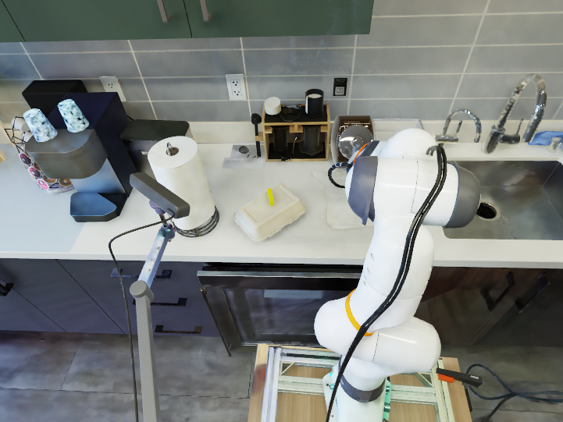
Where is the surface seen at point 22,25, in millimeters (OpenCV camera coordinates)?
(-664, -476, 923)

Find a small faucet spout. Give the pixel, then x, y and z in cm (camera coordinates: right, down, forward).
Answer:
[479, 131], at (70.5, -28.3, 128.1)

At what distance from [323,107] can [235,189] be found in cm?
46.8

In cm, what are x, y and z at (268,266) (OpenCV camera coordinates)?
(-4.5, 18.8, 123.2)

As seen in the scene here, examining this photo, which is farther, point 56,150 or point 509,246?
point 509,246

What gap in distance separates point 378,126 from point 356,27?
2.117 feet

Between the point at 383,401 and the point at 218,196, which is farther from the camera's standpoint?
the point at 218,196

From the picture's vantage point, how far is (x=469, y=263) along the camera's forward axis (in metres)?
1.16

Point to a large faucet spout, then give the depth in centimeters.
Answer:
(533, 124), 113.7 centimeters

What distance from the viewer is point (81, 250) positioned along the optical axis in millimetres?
1246

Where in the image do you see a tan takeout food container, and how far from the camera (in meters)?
(248, 220), 1.200 meters

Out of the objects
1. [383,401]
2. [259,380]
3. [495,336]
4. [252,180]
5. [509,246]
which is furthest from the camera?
[495,336]

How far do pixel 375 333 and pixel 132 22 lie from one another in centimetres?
92.6

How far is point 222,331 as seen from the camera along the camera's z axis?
1.58 m

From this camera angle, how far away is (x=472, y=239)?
3.942 ft

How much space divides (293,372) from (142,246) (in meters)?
0.65

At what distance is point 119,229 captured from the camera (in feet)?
4.26

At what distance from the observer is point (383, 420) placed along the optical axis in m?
0.91

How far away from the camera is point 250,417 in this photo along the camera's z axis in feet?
3.31

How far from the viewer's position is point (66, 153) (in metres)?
1.09
